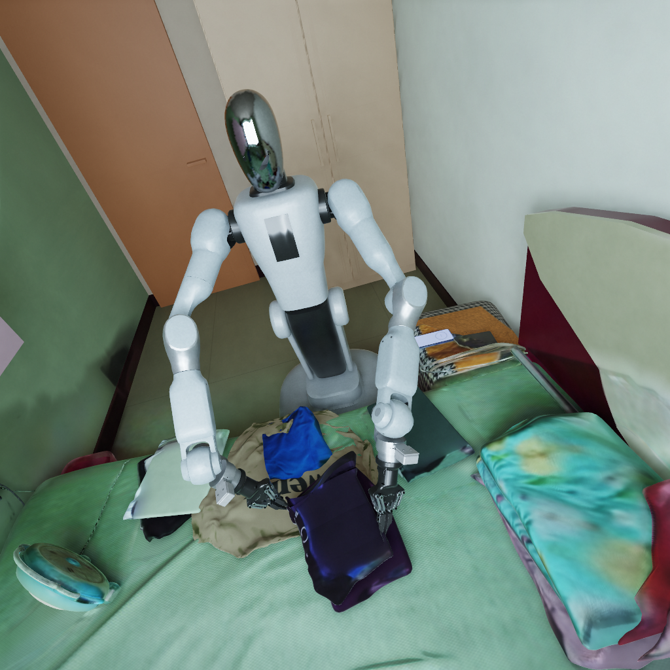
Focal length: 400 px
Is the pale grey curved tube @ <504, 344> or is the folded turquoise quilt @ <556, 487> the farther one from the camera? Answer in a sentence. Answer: Seen from the camera, of the pale grey curved tube @ <504, 344> and the folded turquoise quilt @ <556, 487> the further one is the pale grey curved tube.
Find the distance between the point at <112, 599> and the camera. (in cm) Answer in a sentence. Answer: The depth of the point at <112, 599> is 112.7 centimeters.
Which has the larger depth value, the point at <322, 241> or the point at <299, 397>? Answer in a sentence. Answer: Between the point at <322, 241> and the point at <299, 397>, the one lying at greater depth is the point at <299, 397>.
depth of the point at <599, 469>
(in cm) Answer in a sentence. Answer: The camera is separated from the point at <599, 469> by 96.5 centimeters.
